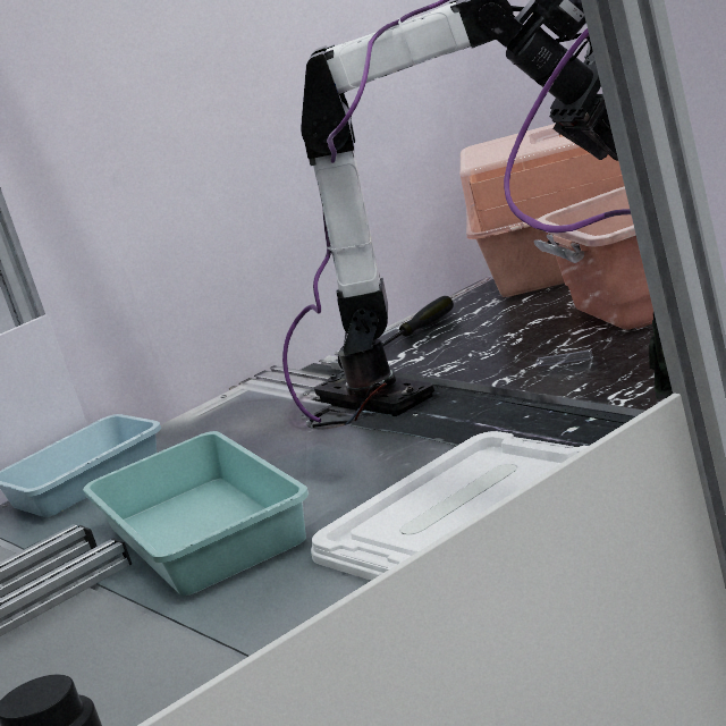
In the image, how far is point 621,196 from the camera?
2.22 m

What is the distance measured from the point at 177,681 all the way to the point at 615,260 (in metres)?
0.87

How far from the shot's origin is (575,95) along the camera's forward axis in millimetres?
1969

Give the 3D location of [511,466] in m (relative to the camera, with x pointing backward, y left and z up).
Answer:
(-1.703, -0.166, -0.116)

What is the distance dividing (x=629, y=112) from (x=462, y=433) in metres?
0.87

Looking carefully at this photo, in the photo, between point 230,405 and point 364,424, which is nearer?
point 364,424

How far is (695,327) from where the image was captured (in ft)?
3.58

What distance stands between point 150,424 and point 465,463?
560 millimetres

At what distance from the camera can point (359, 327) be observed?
6.712 ft

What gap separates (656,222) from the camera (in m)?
1.09

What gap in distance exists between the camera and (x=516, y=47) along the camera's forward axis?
1.94m

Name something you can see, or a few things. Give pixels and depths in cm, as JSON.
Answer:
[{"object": "teal tub", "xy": [199, 508], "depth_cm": 189.8}]

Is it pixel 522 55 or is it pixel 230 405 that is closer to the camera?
pixel 522 55

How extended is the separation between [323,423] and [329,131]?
1.309 ft

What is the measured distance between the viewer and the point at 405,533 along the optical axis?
1.62 m

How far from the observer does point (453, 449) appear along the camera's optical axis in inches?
70.43

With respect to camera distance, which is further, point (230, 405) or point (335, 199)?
point (230, 405)

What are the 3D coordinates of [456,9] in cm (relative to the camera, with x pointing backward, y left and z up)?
(-191.0, -11.8, 44.5)
